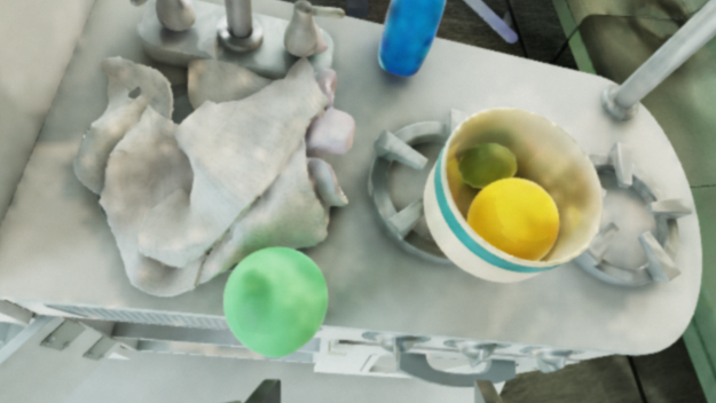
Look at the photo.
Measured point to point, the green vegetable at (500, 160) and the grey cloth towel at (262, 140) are 6.8 in apart.
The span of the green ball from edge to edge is 2.5 in.
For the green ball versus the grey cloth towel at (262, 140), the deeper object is the grey cloth towel.
